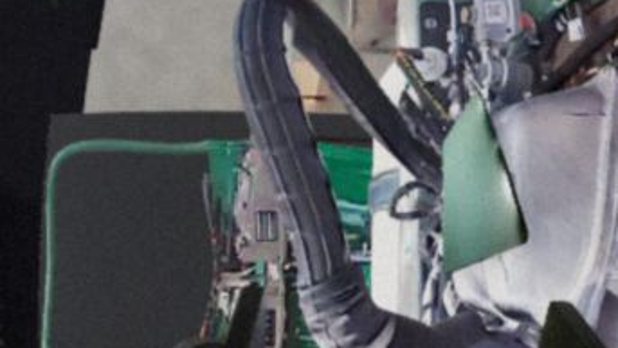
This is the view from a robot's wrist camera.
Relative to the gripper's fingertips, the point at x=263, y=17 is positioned 7.2 cm left, 10.5 cm up and 22.3 cm forward.
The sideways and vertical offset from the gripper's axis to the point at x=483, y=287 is 7.8 cm right and 6.9 cm down.
